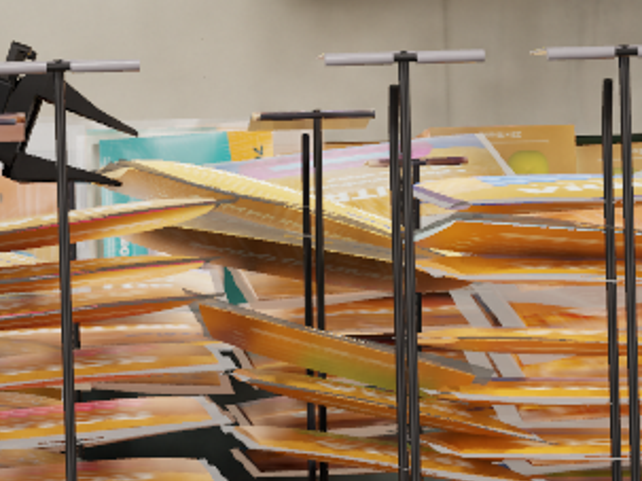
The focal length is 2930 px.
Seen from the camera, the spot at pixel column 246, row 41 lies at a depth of 3.1 metres.
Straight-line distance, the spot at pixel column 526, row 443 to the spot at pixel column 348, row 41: 1.6 metres.
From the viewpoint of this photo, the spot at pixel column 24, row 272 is 1.6 metres away.
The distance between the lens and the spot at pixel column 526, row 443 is 1.6 metres.
